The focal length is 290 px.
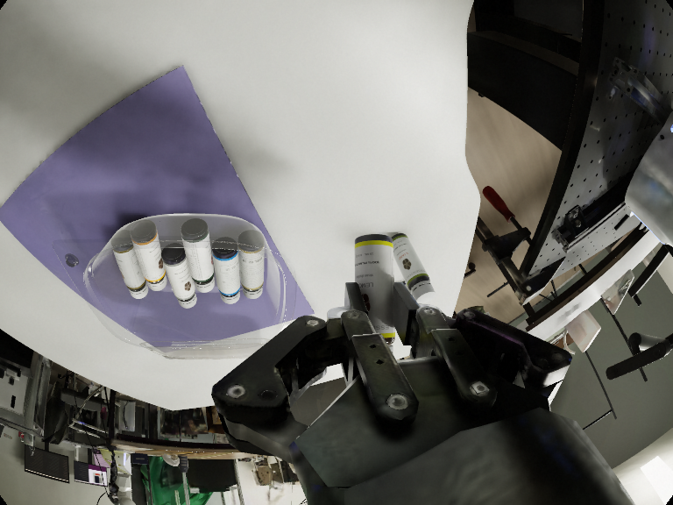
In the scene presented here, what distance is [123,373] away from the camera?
1.411 ft

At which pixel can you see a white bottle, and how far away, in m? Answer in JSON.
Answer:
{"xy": [403, 260], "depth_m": 0.280}

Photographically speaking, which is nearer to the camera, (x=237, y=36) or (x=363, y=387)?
(x=363, y=387)

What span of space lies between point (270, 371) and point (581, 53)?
1.229ft

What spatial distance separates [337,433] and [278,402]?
0.74 inches

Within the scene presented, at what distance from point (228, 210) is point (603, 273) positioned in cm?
146.2

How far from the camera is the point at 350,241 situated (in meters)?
0.295

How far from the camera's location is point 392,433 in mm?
63

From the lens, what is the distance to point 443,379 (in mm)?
84

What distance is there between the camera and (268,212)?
24.2 cm

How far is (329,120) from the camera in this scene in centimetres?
19.2

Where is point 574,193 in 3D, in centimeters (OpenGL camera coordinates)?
(30.8, 7.7, -27.5)

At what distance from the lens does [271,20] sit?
129 mm

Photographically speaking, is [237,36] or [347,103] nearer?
[237,36]

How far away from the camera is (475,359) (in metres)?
0.083

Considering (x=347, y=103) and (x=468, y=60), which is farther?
(x=468, y=60)

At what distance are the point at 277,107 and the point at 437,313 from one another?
6.37 inches

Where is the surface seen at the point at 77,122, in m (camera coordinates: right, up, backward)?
(-0.185, 0.093, -0.129)
